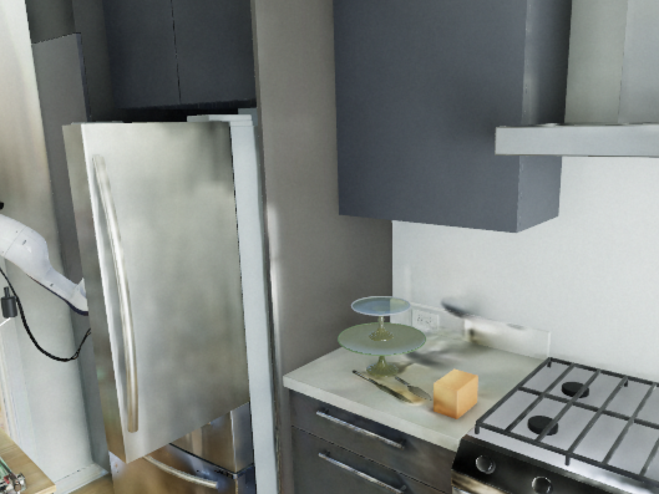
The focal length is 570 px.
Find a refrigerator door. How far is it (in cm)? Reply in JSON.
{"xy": [158, 258], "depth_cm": 150.7}
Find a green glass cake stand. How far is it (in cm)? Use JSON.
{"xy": [405, 335], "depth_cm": 193.9}
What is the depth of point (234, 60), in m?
1.81
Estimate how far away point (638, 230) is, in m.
1.73
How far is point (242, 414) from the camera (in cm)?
185.6
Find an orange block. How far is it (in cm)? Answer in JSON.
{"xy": [464, 390], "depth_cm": 161.7}
